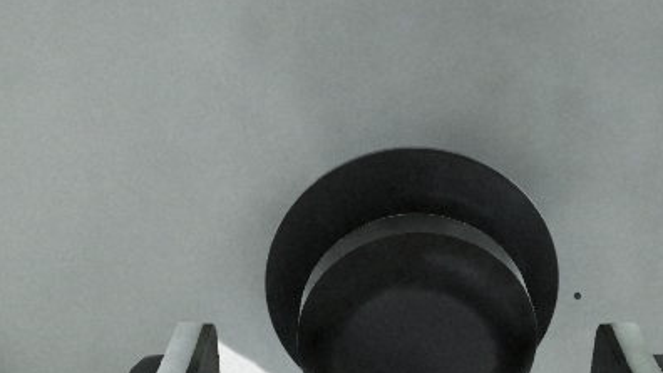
the surface at 200,370 camera distance ... 161 millimeters
the surface at 400,281 camera range ... 163 millimeters
the surface at 367,261 depth value ... 164 millimeters
the surface at 613,358 camera depth ... 160 millimeters
